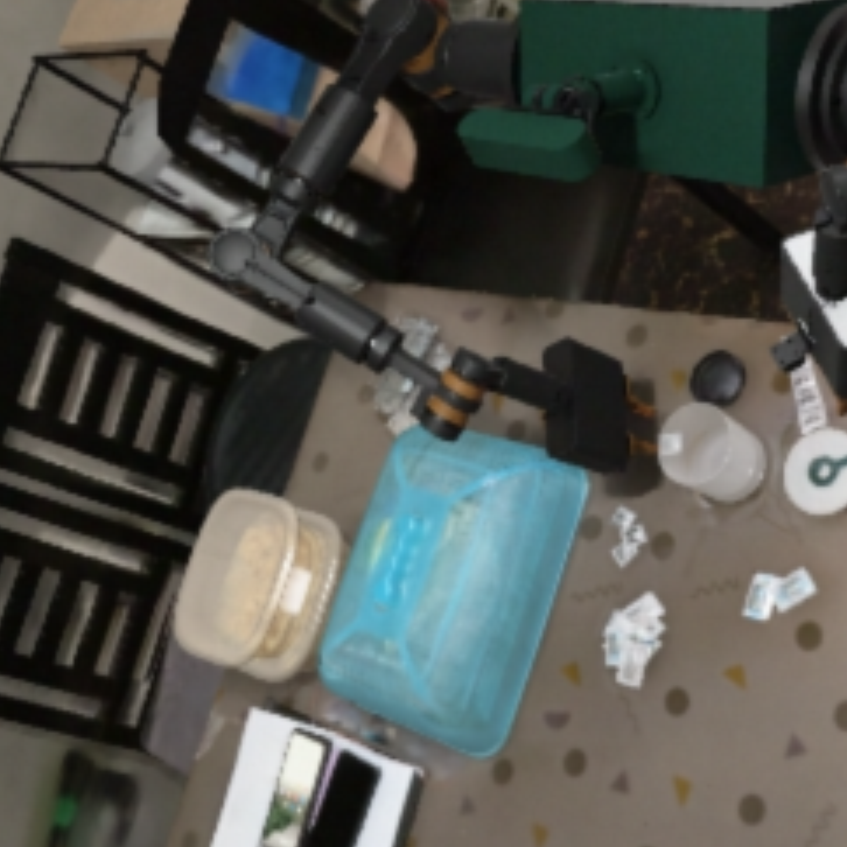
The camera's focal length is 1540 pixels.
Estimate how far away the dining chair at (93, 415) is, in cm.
276.3
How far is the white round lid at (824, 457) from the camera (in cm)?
178.8
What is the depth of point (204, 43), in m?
2.329
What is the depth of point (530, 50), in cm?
166.8
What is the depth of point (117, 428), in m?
2.768
